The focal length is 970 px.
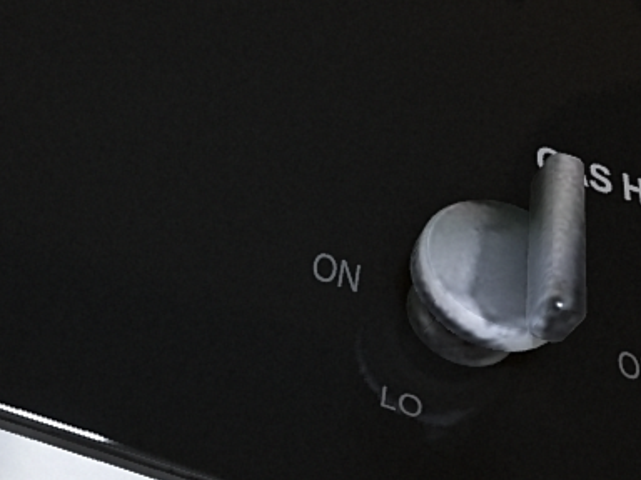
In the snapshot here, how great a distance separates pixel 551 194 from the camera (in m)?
0.22

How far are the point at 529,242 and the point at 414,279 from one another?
0.03 meters

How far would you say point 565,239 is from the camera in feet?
0.70

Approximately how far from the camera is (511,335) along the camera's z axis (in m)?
0.21

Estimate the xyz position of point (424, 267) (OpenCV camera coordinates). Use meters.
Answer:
(0.022, 0.006, 0.214)

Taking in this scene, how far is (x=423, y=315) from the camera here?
0.23 m

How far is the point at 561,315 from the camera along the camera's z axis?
203 millimetres

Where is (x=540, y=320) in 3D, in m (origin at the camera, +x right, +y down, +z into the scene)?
(0.044, 0.016, 0.206)

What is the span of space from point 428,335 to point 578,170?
0.05 metres

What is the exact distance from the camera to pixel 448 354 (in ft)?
0.74

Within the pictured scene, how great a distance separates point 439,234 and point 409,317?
0.02 m

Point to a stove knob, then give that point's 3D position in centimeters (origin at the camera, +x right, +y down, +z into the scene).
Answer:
[468, 280], at (3.1, 0.8, 21.4)

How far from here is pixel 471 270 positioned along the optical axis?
0.22 meters

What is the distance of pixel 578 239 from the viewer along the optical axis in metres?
0.21
